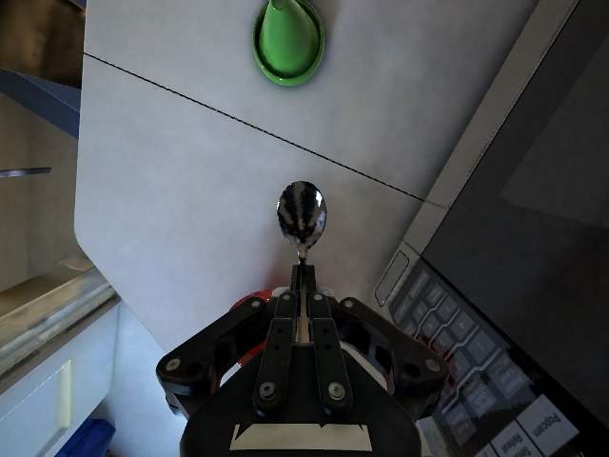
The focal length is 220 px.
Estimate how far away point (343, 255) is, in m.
0.30
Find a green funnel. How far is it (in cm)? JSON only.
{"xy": [293, 27], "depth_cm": 17.2}
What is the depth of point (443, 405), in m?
0.14
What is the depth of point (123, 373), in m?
1.39
